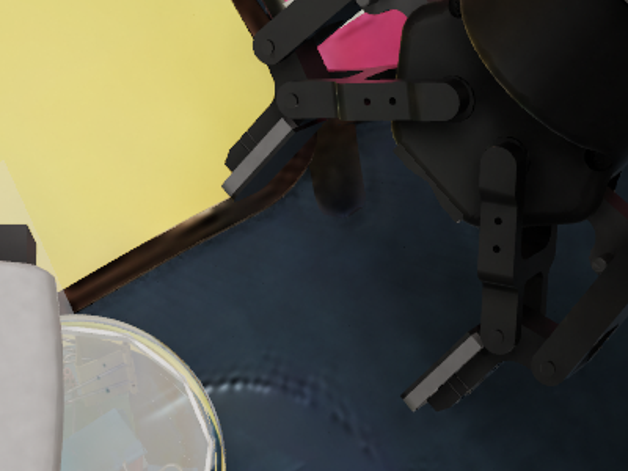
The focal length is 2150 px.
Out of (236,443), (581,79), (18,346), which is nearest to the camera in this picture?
(18,346)

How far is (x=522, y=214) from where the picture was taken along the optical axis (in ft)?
2.176

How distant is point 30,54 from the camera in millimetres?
826

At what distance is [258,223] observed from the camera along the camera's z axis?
81.6cm

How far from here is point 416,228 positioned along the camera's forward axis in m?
0.817

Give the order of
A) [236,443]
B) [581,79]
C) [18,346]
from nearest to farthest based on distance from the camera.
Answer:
[18,346] → [581,79] → [236,443]

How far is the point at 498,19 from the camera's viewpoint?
62.8cm

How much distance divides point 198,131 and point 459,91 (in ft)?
0.606

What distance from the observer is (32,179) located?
81.5 cm

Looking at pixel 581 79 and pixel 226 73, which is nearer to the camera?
pixel 581 79

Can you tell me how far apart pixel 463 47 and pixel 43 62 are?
22.3 cm

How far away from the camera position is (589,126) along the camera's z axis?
62.9 centimetres

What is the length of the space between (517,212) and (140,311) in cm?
19.9

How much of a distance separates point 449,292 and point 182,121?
0.121m

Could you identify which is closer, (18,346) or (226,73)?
(18,346)

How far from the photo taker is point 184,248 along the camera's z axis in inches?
31.89

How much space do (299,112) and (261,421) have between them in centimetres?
15.3

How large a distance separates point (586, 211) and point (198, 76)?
21.8cm

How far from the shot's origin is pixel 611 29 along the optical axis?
610mm

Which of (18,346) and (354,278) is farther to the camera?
(354,278)

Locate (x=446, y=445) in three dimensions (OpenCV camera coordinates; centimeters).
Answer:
(4.9, 7.8, 80.0)

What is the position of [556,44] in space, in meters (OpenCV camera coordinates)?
(0.069, -0.055, 0.618)

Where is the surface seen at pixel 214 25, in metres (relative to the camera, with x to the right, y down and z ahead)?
(-0.039, -0.081, 0.830)
